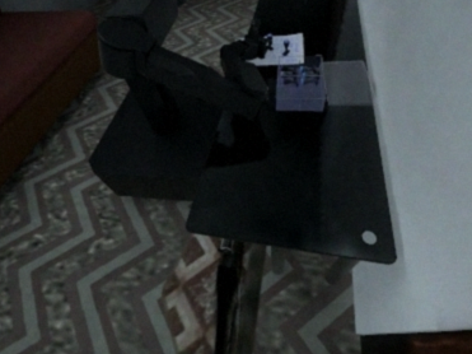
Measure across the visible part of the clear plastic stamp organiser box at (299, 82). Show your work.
Physical span ≈ 16.1 cm
Opposite edges: (277, 82), (324, 82)
Span in pixels = 324 - 277 = 47 px
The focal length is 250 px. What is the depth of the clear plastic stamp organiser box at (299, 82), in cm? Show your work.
Depth = focal length · physical span / span in pixels = 250 · 16.1 / 47 = 85.6 cm
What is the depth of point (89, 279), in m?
1.059
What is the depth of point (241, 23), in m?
2.202
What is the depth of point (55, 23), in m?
1.668
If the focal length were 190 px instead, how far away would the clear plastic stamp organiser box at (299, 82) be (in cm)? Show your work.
Depth = focal length · physical span / span in pixels = 190 · 16.1 / 47 = 65.1 cm
